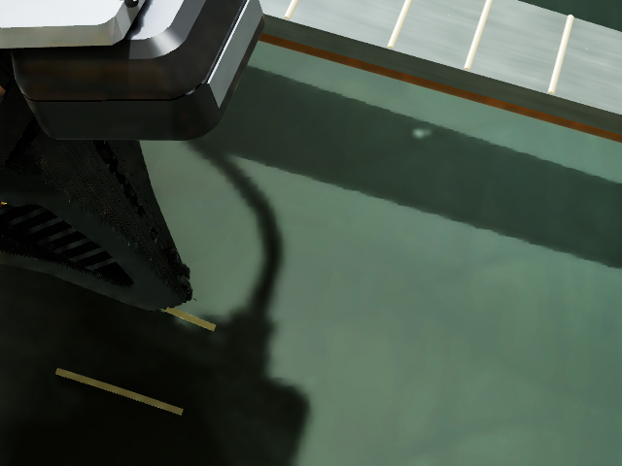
Input: camera to the thin yellowish rod at pixel 136,396 distance pls
Use inches.
Output: 13.1
Input: Pixel 145,111 and pixel 511,103: which is further from the camera?
Output: pixel 511,103
Input: Please tell me the depth of pixel 222,314 as seen from the camera. Use inches.
Output: 14.0
Input: Does the camera see pixel 606,421 at a greater distance than pixel 240,123? Reply YES or NO.
Output: NO
Input: How far does the camera sit from pixel 415,355 (inches)?
Output: 13.9
